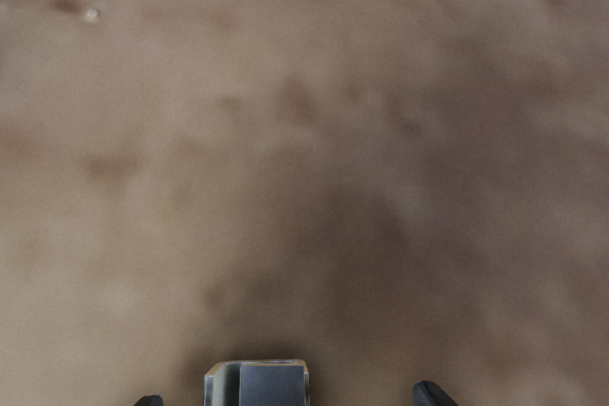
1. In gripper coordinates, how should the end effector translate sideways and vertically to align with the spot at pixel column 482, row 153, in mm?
It's 76mm right and 54mm up.
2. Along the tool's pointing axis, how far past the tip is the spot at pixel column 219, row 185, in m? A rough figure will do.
0.05m.
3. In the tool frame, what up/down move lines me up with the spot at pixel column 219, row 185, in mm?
It's 45mm up.
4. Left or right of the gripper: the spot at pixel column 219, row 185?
My answer: left.
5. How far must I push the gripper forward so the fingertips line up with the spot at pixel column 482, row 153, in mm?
I'd say 54mm.
